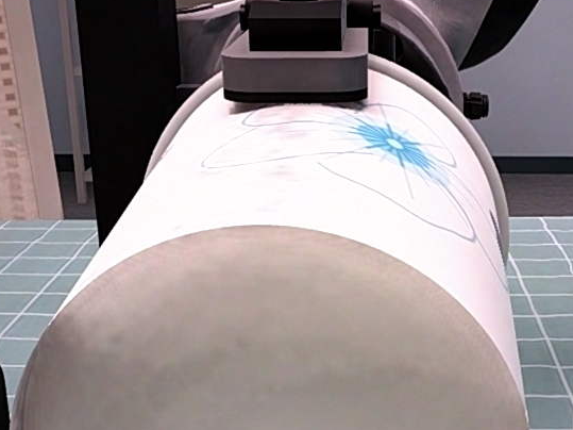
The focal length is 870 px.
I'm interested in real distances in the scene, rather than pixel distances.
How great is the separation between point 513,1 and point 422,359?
28.2 centimetres

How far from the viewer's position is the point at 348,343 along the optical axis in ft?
0.30

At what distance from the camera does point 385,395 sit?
0.09m

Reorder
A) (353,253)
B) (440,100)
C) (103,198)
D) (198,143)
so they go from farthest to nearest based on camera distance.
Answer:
1. (103,198)
2. (440,100)
3. (198,143)
4. (353,253)

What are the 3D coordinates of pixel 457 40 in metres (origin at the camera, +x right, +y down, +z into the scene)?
(0.070, -0.071, 0.347)

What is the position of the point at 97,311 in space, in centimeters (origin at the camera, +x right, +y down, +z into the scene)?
(-2.0, 1.0, 9.4)

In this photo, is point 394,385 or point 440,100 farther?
point 440,100

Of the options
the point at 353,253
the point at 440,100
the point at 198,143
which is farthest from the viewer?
the point at 440,100

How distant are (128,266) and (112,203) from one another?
0.20 metres

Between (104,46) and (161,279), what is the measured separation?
0.19 metres

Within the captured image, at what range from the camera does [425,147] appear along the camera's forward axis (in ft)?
0.41

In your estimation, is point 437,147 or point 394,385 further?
point 437,147

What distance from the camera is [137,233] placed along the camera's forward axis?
94 millimetres

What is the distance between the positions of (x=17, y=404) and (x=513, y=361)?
0.05 metres

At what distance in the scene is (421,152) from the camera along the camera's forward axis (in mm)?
122

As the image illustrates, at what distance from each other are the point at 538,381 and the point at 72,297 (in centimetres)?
48.4

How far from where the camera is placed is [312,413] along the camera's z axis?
9.5 centimetres

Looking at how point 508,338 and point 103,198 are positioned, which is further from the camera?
point 103,198

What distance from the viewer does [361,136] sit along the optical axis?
11.7 cm

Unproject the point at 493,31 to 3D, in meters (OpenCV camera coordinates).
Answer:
(0.085, -0.076, 0.349)

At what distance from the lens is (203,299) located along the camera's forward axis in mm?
92

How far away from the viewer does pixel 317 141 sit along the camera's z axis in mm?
111

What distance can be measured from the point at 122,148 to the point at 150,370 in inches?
7.63
